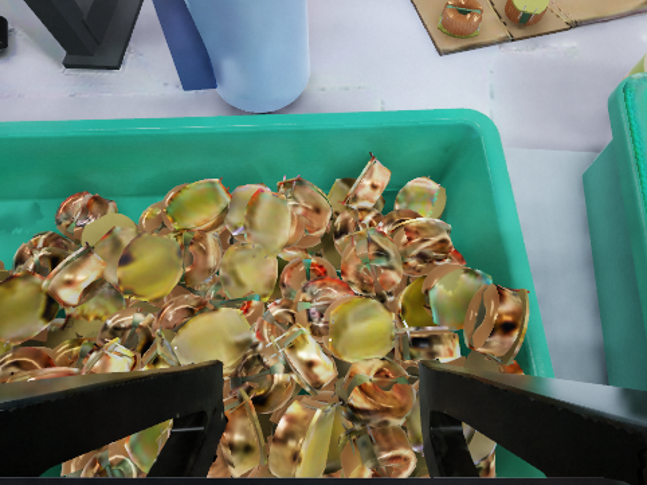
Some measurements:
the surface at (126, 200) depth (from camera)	25.7 centimeters
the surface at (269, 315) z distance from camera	19.1 centimeters
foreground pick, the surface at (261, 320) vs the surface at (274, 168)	The surface at (261, 320)
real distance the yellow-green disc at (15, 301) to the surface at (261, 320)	11.6 centimeters
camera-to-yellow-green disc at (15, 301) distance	19.3 centimeters
